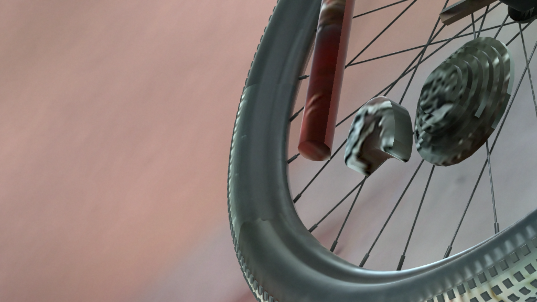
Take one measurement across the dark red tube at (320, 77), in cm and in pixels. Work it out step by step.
True size ≈ 3.1 cm
Endpoints: (309, 76), (342, 81)
Size in pixels = √((342 − 309)² + (81 − 76)²) = 33 px
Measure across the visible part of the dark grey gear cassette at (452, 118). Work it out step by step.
True size ≈ 11.5 cm
Endpoints: (429, 162), (496, 39)
Size in pixels = √((496 − 429)² + (162 − 39)²) = 140 px
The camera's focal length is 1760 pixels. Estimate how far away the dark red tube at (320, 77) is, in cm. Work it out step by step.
Depth = focal length × true size / size in pixels = 1760 × 3.1 / 33 = 165.3 cm
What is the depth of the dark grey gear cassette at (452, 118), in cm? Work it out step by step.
Depth = focal length × true size / size in pixels = 1760 × 11.5 / 140 = 144.6 cm
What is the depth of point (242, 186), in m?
1.66
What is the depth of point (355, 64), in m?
1.70
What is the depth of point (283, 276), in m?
1.52
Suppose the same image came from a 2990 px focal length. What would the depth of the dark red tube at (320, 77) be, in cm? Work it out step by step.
Depth = focal length × true size / size in pixels = 2990 × 3.1 / 33 = 280.9 cm
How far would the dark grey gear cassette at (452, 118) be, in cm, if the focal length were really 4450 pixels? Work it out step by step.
Depth = focal length × true size / size in pixels = 4450 × 11.5 / 140 = 365.5 cm
